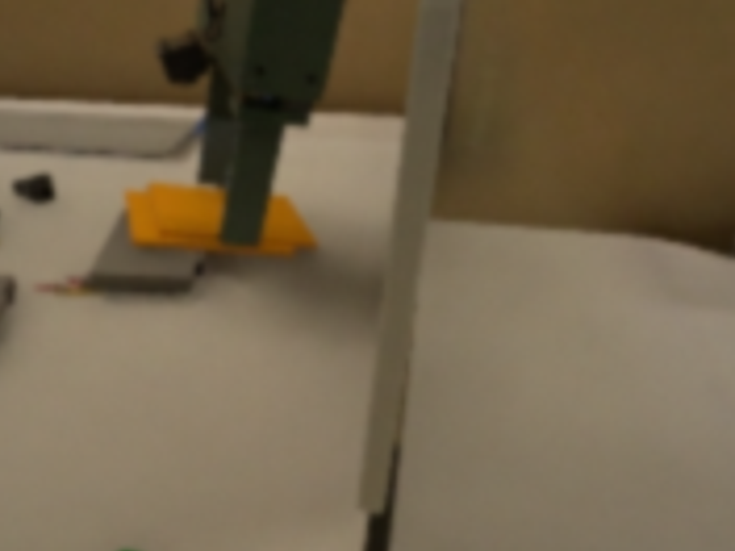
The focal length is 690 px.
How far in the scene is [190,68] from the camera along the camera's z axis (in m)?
0.384

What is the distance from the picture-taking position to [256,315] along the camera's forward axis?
1.209 feet

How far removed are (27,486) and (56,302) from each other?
149 mm

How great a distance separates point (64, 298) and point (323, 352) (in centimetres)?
15.5

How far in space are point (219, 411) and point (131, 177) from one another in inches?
12.72

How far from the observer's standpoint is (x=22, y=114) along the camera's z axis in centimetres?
70.3

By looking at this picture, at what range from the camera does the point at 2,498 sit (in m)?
0.230

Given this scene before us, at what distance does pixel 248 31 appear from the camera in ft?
1.068

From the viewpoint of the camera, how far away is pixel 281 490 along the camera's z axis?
0.253 meters

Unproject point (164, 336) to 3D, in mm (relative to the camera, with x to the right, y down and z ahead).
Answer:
(-110, 32, 342)

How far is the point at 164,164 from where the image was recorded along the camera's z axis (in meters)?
0.582

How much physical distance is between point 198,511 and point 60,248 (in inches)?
10.10

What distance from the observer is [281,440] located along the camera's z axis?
279mm

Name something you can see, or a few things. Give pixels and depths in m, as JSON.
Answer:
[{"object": "grey stamp pad case", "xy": [131, 277], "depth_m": 0.370}]

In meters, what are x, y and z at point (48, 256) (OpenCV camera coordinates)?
(-0.210, -0.012, 0.412)
